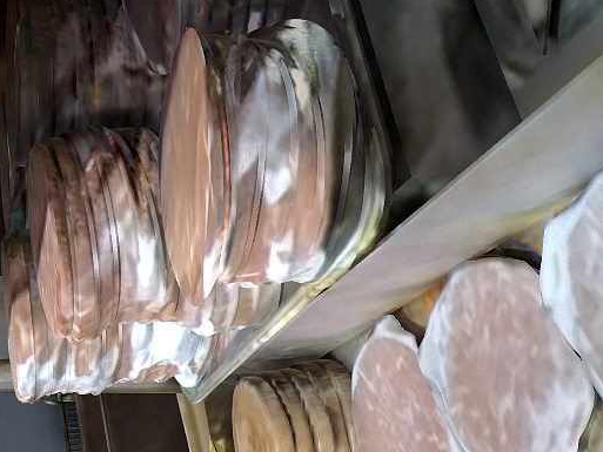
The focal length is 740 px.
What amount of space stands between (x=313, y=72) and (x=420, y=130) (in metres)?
0.05

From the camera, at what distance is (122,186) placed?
36.0cm

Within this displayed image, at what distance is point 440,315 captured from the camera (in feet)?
1.30

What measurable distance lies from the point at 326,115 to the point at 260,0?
8.7 cm

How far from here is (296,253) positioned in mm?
295

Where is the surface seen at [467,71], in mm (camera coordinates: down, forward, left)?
(-67, 323, -71)

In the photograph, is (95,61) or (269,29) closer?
(269,29)

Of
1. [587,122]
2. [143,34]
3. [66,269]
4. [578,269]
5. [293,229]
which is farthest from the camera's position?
[143,34]

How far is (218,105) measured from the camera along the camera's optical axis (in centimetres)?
27.1

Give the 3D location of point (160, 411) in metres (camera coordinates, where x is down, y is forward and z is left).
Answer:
(0.167, 0.661, 0.127)

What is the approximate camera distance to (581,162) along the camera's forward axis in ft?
0.93

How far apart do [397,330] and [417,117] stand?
0.17 metres

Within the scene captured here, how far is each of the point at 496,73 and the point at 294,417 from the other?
0.26m

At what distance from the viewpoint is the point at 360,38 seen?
1.032 feet

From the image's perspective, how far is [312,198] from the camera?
0.916 ft

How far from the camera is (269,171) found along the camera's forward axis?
274 millimetres

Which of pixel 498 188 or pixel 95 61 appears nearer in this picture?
pixel 498 188
